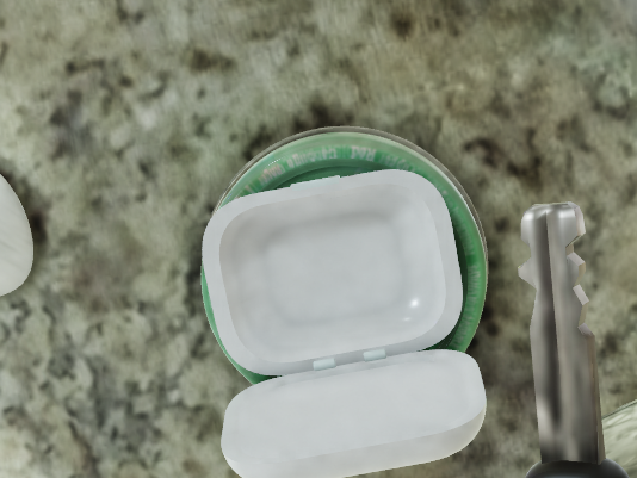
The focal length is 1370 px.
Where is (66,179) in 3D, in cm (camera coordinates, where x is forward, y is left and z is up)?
(35.7, 6.4, 1.5)

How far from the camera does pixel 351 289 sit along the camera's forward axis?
0.34 meters

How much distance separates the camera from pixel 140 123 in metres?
0.35

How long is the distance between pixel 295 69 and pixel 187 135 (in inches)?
1.26

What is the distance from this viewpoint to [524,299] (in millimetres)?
357

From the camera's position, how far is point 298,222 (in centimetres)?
33.6

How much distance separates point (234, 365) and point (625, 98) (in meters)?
0.12

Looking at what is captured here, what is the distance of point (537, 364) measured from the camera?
156mm

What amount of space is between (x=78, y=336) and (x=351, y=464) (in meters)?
0.10

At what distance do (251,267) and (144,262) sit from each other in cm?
3.6

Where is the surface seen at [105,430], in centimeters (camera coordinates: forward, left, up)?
(36.7, 5.7, -5.1)

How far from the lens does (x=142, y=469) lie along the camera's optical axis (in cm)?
36.9

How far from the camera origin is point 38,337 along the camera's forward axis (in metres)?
0.36

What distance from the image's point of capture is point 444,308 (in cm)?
33.0

